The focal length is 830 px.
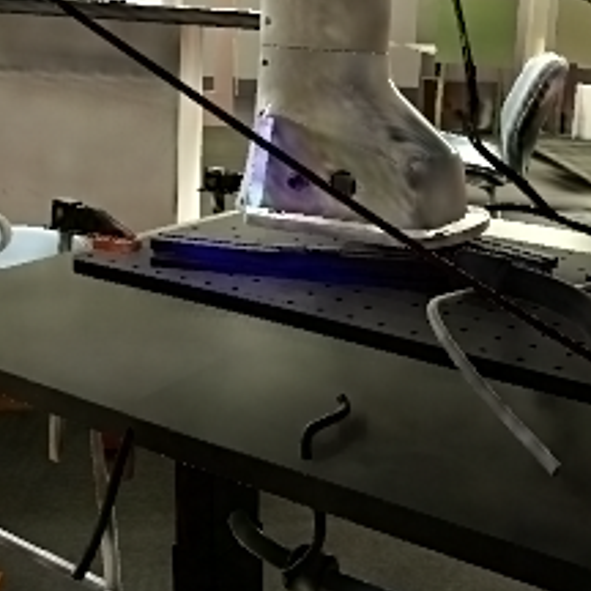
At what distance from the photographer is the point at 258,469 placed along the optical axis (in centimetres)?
44.2

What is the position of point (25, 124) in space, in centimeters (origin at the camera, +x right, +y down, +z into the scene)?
(-62.4, -41.2, 204.1)

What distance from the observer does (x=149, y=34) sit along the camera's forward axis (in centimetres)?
197.3

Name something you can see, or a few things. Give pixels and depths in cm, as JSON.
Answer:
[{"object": "white cable", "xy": [543, 455], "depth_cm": 41.0}]

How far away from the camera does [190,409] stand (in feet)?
1.623

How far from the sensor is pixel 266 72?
67.6cm

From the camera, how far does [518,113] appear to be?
195.0 cm

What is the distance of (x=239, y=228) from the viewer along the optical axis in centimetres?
83.5

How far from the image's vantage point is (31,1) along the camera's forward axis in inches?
64.04

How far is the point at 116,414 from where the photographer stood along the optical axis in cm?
49.4

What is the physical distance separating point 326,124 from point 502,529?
366 millimetres

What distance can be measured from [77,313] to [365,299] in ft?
0.682

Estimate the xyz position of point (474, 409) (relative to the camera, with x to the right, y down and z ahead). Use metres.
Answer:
(0.107, 0.066, 0.490)
